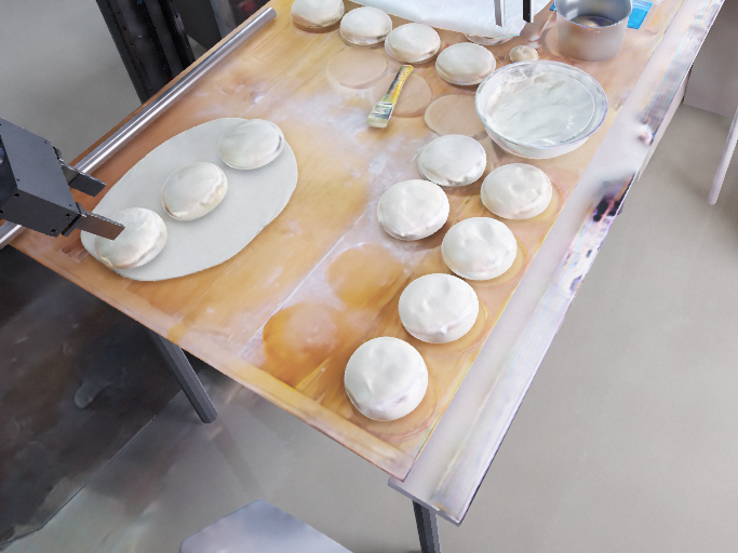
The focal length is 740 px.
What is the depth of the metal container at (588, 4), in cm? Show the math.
Actual span ~ 12.0 cm
Edges: (556, 22), (627, 22)
Apparent span = 627 - 556 = 71 px
Distance from the camera = focal length * actual span / apparent span = 740 * 12.0 / 71 = 125.1 cm
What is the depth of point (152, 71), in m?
1.651
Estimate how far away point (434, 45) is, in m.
1.335
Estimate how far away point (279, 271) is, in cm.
103.6
